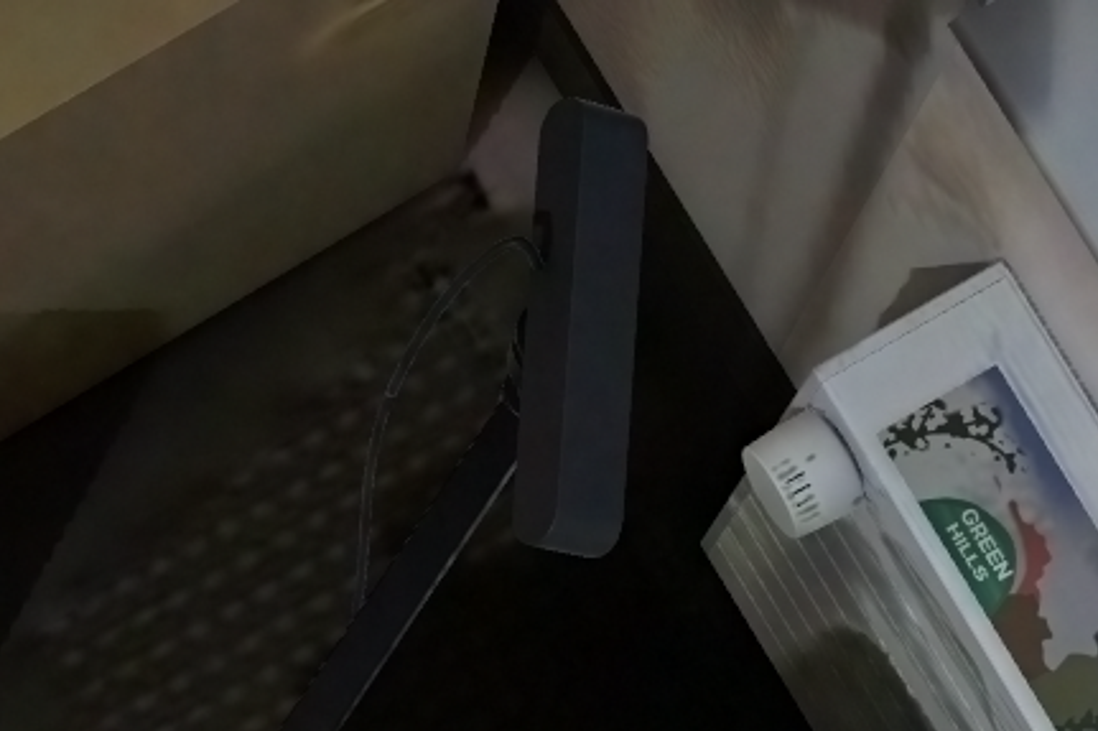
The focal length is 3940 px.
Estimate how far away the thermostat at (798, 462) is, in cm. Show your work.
True span ≈ 5.9 cm
Endpoints: (778, 425), (831, 522)
Span in the image = √((831 − 778)² + (522 − 425)²) = 111 px
Distance from the camera = focal length × true span ÷ span in the image = 3940 × 5.9 ÷ 111 = 209.4 cm
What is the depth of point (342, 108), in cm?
242.5
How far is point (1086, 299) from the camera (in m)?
2.043
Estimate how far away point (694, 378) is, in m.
2.732
